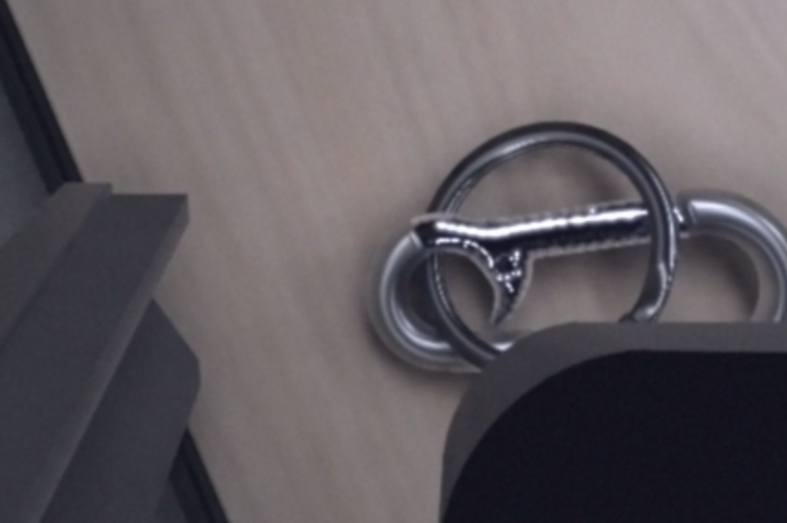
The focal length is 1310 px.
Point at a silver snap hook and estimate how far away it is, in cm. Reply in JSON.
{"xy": [393, 313], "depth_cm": 14.5}
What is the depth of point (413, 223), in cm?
14.5
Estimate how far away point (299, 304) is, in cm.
15.3
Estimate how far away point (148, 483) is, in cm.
11.2
